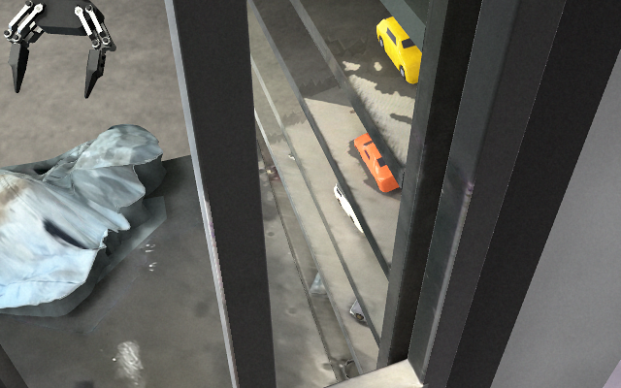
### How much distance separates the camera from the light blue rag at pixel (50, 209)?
The distance between the lens and the light blue rag at pixel (50, 209) is 83.0 cm.

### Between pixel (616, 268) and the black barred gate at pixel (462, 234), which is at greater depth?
Of pixel (616, 268) and the black barred gate at pixel (462, 234), the one sitting further away is pixel (616, 268).

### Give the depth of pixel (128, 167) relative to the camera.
Along the camera's viewing axis, pixel (128, 167) is 88.6 cm out.

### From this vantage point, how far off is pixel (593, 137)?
The estimated depth of pixel (593, 137) from the camera is 42.2 cm.

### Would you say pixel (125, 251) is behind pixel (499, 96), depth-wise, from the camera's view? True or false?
True.

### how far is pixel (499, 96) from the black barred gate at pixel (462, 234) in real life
The straight-line distance between the black barred gate at pixel (462, 234) and pixel (499, 96) is 10.1 cm.

